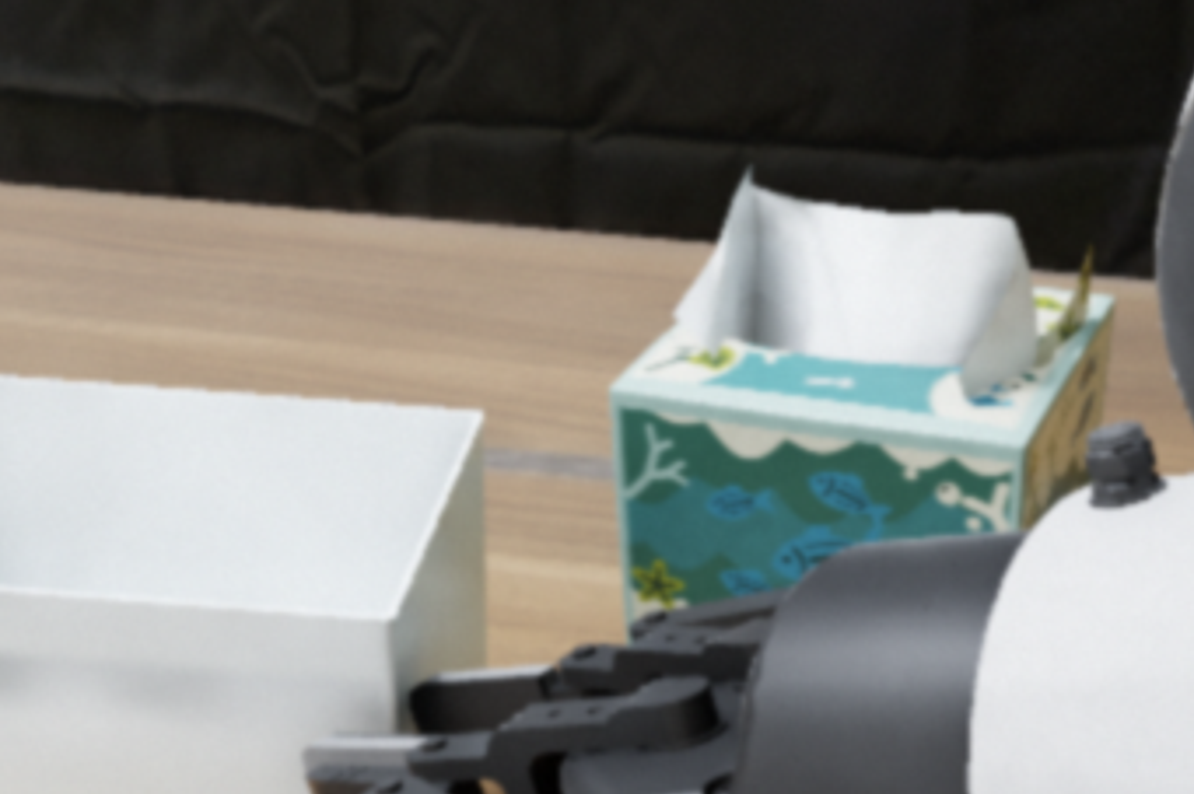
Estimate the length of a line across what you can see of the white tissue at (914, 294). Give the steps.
True span ~ 8.7 cm
Opposite edges: (711, 260), (1036, 315)
Span in pixels = sqrt((1036 - 711)**2 + (315 - 260)**2) = 330 px
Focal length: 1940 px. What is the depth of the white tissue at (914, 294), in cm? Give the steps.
Depth = focal length * true span / span in pixels = 1940 * 8.7 / 330 = 51.1 cm
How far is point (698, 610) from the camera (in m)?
0.407
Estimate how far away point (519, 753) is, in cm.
34.9
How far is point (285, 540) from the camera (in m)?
0.513
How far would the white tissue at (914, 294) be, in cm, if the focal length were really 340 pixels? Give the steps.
Depth = focal length * true span / span in pixels = 340 * 8.7 / 330 = 9.0 cm
